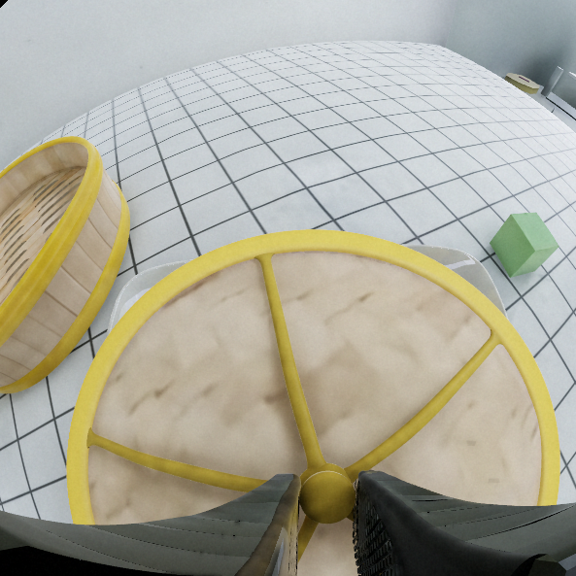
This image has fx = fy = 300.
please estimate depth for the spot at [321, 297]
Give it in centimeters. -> Around 11.5 cm
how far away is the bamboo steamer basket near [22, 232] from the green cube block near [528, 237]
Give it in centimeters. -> Around 40.8 cm
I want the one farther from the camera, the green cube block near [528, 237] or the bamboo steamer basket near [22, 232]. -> The bamboo steamer basket
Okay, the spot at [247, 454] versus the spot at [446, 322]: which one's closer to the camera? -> The spot at [247, 454]
